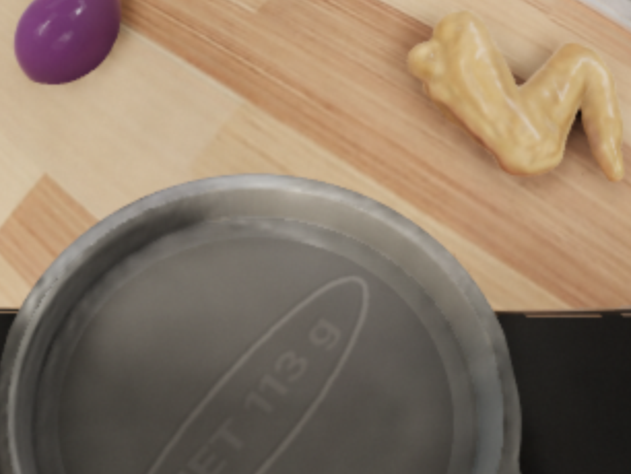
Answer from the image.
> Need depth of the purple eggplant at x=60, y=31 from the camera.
16.0 cm
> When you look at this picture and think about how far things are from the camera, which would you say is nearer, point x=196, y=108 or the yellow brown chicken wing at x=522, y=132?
the yellow brown chicken wing at x=522, y=132
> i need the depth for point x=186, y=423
6.8 cm
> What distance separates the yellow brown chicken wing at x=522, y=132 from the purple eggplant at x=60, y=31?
15.1 cm
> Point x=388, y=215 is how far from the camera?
7.7 cm
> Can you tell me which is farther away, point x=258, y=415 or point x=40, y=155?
point x=40, y=155
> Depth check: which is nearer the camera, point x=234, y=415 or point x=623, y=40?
point x=234, y=415
